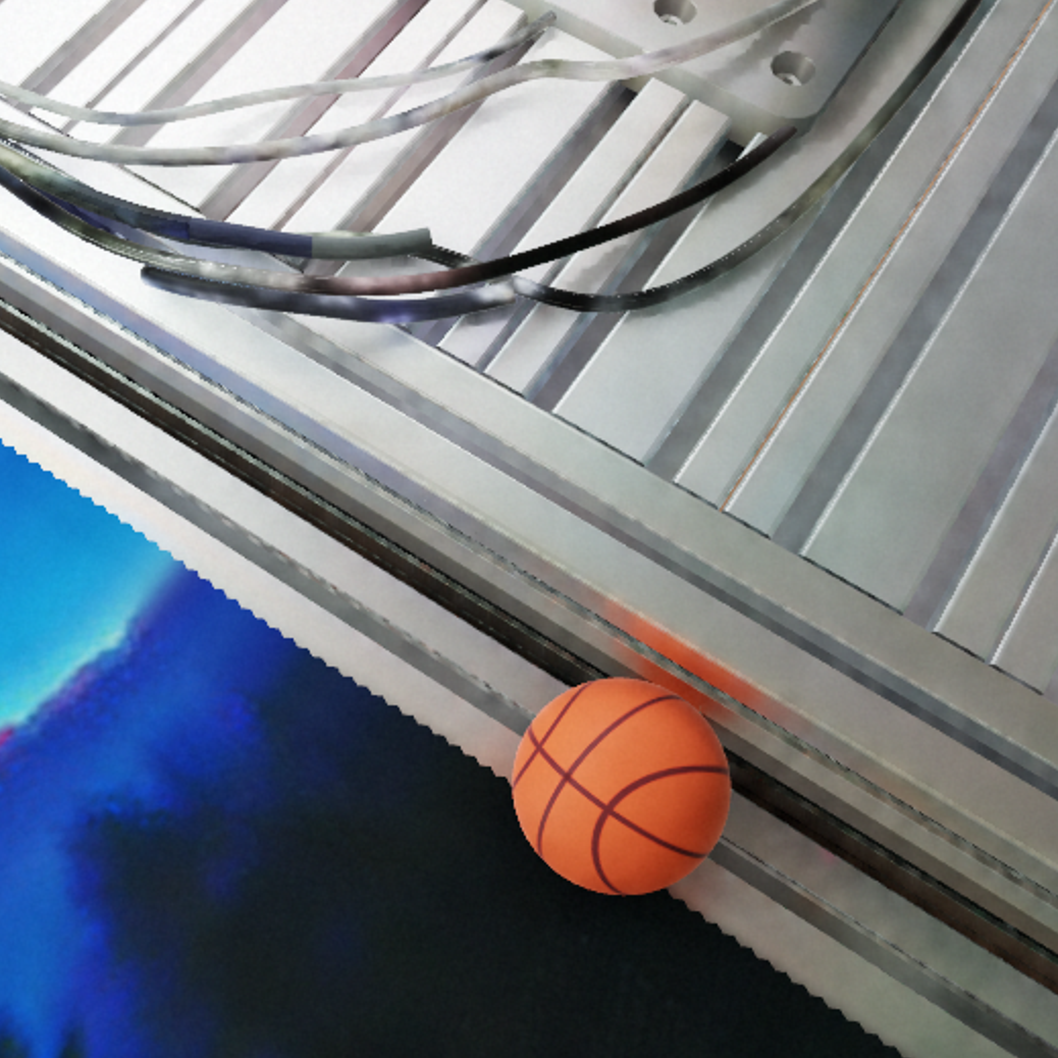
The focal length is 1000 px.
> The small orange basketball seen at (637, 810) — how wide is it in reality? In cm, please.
6.0
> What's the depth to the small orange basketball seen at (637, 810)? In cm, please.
26.4
